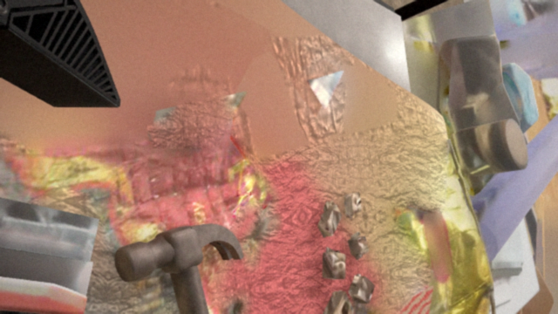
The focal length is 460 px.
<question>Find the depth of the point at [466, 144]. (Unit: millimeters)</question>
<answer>787 millimeters</answer>
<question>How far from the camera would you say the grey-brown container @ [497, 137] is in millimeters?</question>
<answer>752 millimeters</answer>
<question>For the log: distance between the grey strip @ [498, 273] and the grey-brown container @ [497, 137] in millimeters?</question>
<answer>270 millimeters</answer>
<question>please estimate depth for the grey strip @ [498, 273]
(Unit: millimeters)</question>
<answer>852 millimeters</answer>
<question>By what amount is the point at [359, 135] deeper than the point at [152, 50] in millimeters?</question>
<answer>191 millimeters</answer>
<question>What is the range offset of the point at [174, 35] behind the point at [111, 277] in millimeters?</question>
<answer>84 millimeters</answer>
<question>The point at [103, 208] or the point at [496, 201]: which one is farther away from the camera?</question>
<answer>The point at [496, 201]</answer>
